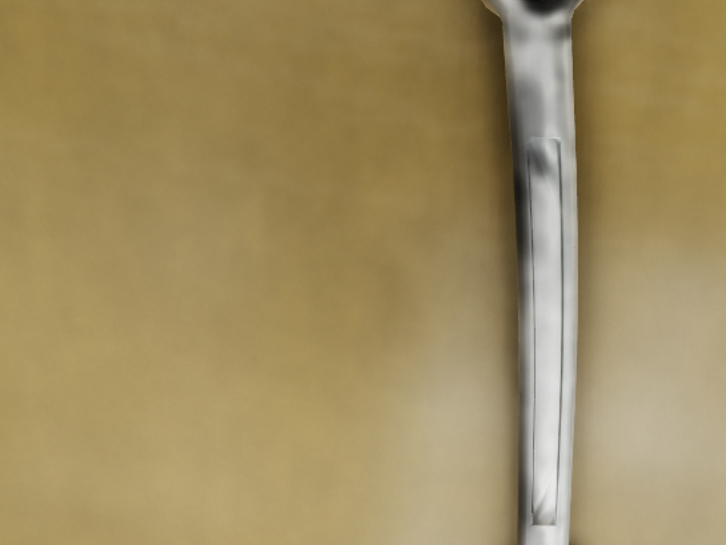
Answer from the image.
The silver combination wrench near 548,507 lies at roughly 129 mm from the camera.
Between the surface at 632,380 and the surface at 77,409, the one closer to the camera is the surface at 632,380.
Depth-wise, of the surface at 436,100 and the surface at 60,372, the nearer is the surface at 436,100.
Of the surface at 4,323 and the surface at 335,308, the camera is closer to the surface at 335,308.
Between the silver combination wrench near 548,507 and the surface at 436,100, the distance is 93 mm.
